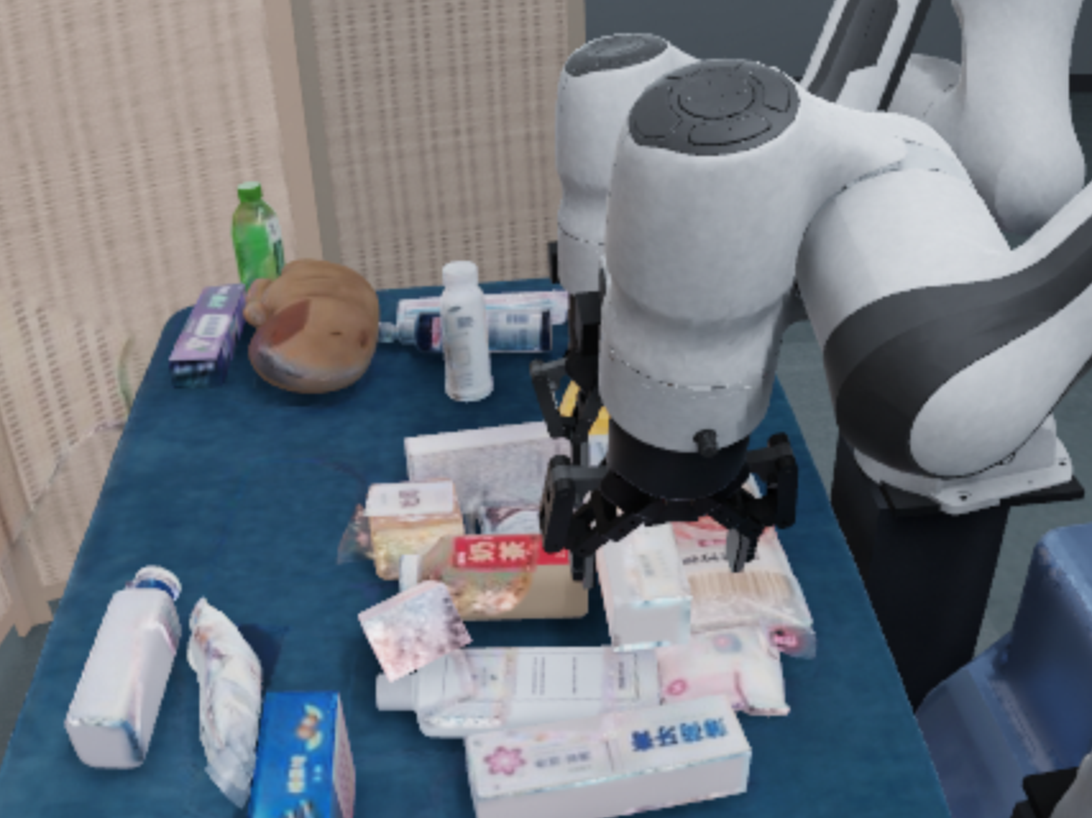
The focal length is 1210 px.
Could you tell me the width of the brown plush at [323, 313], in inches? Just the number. 5.6
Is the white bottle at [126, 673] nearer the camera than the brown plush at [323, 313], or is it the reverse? white bottle
